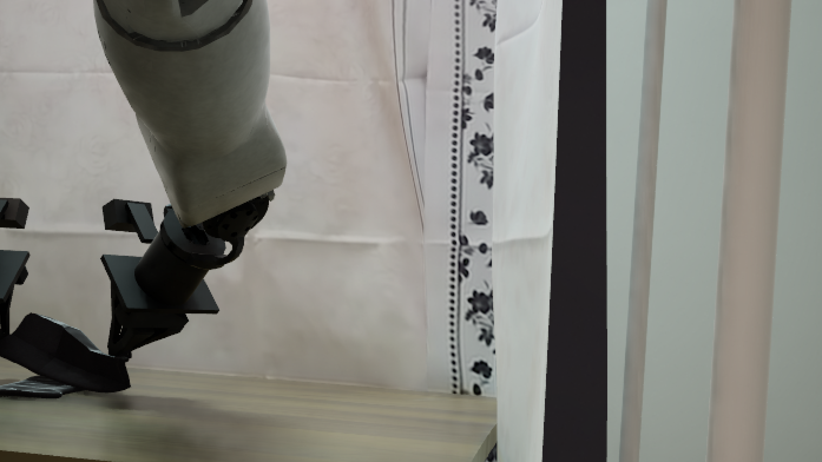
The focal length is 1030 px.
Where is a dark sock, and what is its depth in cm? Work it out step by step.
Pixel: (71, 352)
Endpoints: (52, 379), (73, 327)
Size in the image = √((73 − 52)² + (379 − 327)²) = 56 px
Actual size ≈ 5.8 cm
Distance from the camera = focal length × actual size / size in the image = 1030 × 5.8 / 56 = 106.7 cm
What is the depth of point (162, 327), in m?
0.961
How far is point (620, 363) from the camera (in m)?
1.817
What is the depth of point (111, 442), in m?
0.726
